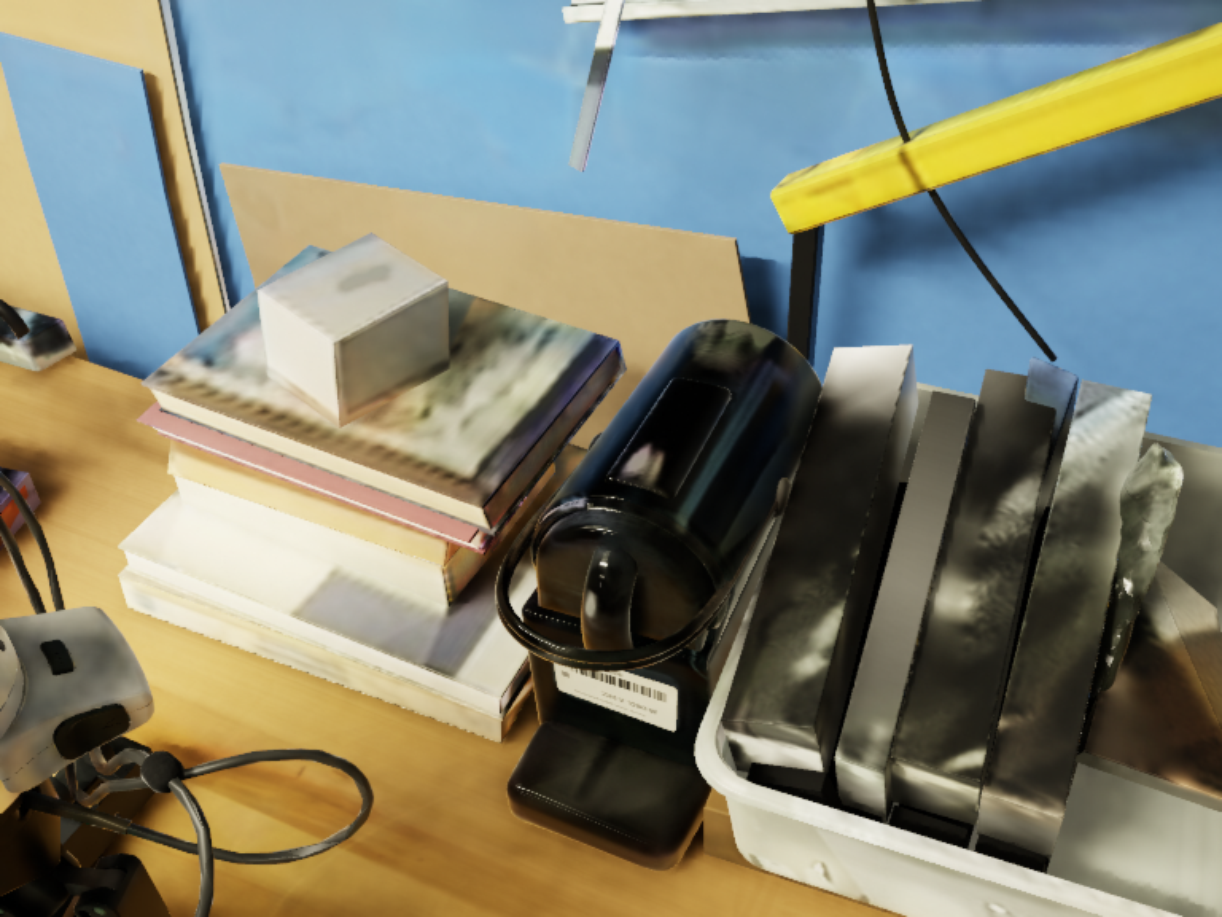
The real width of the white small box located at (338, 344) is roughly 127 mm.
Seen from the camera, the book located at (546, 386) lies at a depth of 850 mm.
